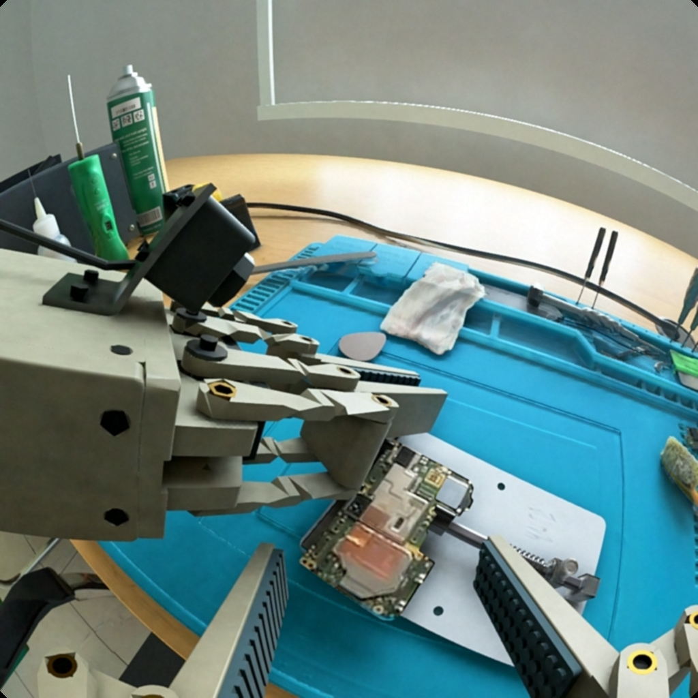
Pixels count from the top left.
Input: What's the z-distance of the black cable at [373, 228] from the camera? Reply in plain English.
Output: The image puts the black cable at [373, 228] at a depth of 35.1 cm.
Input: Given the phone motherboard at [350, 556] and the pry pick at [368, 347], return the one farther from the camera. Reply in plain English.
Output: Of the phone motherboard at [350, 556] and the pry pick at [368, 347], the camera is farther from the pry pick.
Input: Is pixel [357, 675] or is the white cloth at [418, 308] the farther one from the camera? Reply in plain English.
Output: Seen from the camera, of pixel [357, 675] and the white cloth at [418, 308] the further one is the white cloth at [418, 308].
